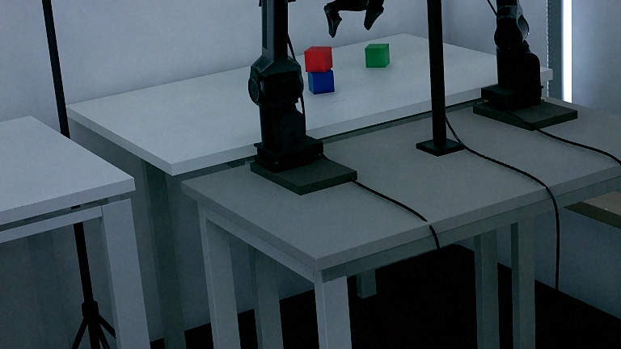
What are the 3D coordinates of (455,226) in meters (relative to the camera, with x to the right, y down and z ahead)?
(0.254, 0.091, 2.070)

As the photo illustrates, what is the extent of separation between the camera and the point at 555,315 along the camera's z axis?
7.381 ft

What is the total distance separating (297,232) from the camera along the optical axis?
204.3 cm

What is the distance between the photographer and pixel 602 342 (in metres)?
3.04

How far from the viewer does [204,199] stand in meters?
2.26

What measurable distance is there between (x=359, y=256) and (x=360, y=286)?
4.692 ft

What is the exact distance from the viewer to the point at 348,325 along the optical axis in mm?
2024

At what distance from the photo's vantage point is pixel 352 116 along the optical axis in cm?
254.9

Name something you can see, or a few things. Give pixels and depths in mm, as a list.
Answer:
- blue cube (324, 80): 2738 mm
- red cube (320, 61): 2727 mm
- green cube (378, 54): 2930 mm

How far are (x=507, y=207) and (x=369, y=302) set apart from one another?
1.30m

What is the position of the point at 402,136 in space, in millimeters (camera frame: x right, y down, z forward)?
(196, -80, 2518)

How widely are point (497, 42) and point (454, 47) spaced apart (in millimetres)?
545

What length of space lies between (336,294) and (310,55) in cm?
87.9

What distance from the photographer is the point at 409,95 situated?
8.776ft

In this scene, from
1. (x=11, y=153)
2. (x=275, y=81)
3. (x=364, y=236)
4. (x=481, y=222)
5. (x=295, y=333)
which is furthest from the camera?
(x=295, y=333)

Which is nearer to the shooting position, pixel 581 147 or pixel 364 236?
pixel 364 236

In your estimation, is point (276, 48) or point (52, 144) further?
point (52, 144)

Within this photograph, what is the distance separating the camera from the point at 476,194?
7.067 ft
